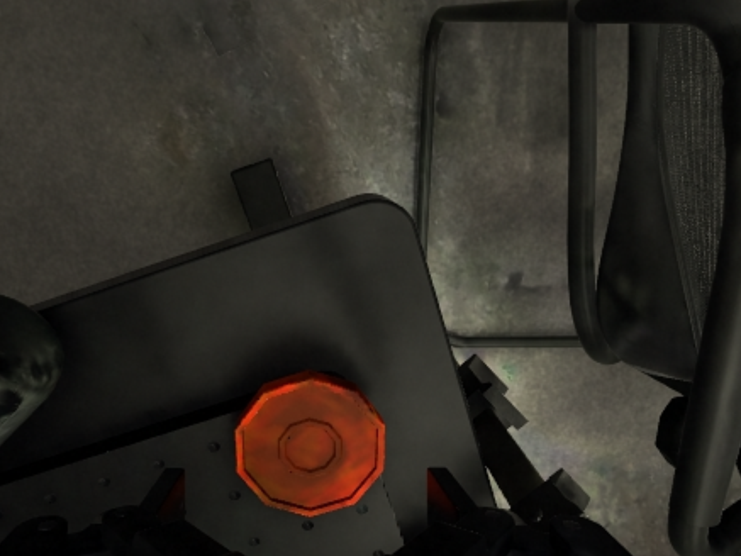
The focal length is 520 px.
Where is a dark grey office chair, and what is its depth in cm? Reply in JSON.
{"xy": [736, 312], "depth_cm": 29.7}
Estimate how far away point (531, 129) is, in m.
0.929
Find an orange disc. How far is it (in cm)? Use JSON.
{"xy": [339, 453], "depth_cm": 21.5}
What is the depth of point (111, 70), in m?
0.895
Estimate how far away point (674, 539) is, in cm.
35.7
